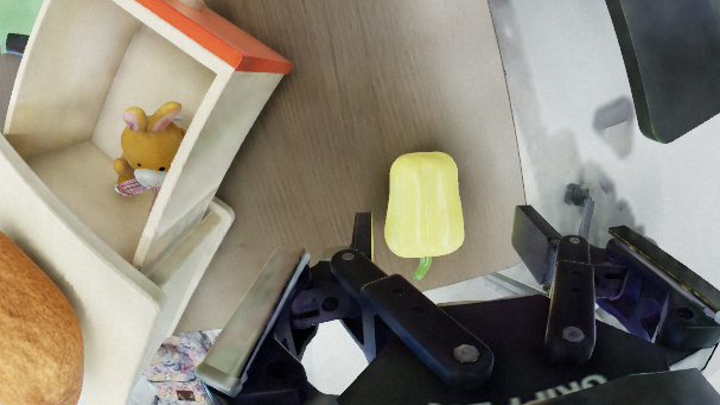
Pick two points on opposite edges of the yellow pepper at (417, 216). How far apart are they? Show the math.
True span ≈ 4.2 cm
Endpoints: (386, 216), (462, 216)
Apparent span = 462 − 386 = 76 px
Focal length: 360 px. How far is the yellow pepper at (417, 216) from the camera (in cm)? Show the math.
Depth = focal length × true span ÷ apparent span = 360 × 4.2 ÷ 76 = 19.9 cm
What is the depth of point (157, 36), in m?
0.184
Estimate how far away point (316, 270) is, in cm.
11.7
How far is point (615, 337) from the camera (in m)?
0.074
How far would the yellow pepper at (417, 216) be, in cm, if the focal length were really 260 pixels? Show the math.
Depth = focal length × true span ÷ apparent span = 260 × 4.2 ÷ 76 = 14.4 cm
